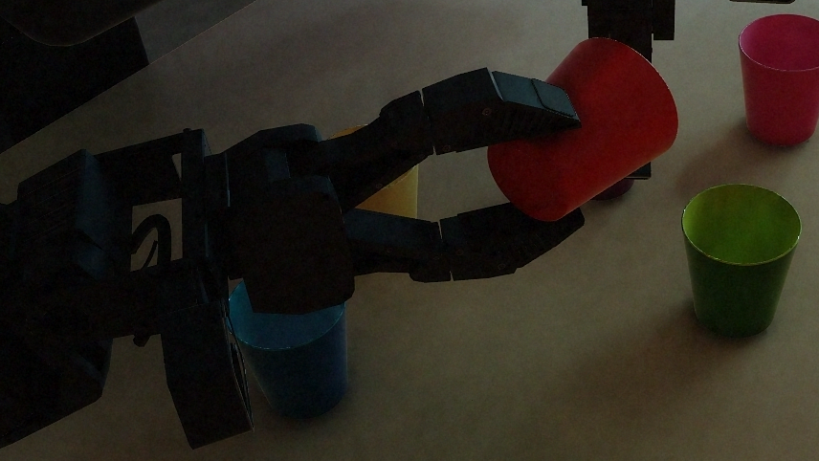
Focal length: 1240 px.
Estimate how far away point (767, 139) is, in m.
0.984
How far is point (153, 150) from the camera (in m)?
0.637
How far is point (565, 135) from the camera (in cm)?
62.6
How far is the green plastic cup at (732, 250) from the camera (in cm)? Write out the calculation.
Actual size ≈ 10.2 cm
Edge pixels: (707, 328), (754, 185)
Size in pixels = √((754 - 707)² + (328 - 185)²) = 151 px
Distance from the camera = focal length × actual size / size in pixels = 1240 × 10.2 / 151 = 83.8 cm
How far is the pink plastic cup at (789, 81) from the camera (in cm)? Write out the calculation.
Actual size ≈ 10.3 cm
Edge pixels: (789, 14), (789, 145)
Size in pixels = 145 - 14 = 131 px
Distance from the camera = focal length × actual size / size in pixels = 1240 × 10.3 / 131 = 97.5 cm
